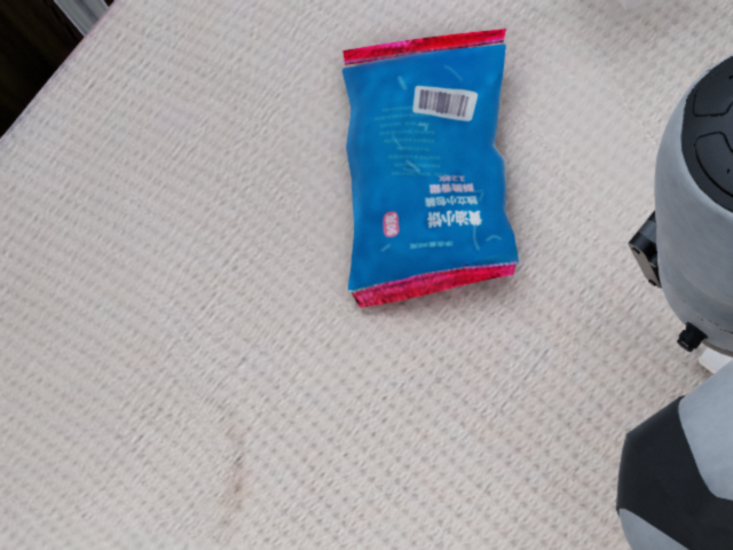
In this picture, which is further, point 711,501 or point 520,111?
point 520,111

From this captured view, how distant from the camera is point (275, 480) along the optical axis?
0.844 meters

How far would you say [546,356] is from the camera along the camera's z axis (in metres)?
0.819

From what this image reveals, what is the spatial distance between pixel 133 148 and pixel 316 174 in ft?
0.498

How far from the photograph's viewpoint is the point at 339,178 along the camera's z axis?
0.891 meters

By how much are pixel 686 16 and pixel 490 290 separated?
23.7 centimetres

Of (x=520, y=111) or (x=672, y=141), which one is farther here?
(x=520, y=111)

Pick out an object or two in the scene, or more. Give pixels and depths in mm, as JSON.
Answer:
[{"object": "blue packet", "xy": [400, 122], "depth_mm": 836}]

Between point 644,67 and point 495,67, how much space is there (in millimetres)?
106

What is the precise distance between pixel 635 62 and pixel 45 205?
45.7 cm

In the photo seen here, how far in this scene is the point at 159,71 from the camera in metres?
0.954

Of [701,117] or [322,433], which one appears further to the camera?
[322,433]

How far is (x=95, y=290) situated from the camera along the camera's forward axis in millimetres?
919

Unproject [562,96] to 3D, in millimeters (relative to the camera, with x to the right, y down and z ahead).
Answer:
(139, -126, 864)

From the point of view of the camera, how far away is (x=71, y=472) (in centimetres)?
88.6

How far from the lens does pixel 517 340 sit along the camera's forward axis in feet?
2.712

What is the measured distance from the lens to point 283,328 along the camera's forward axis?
34.34 inches

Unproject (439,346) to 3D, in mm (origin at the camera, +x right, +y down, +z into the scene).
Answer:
(50, 49, 839)
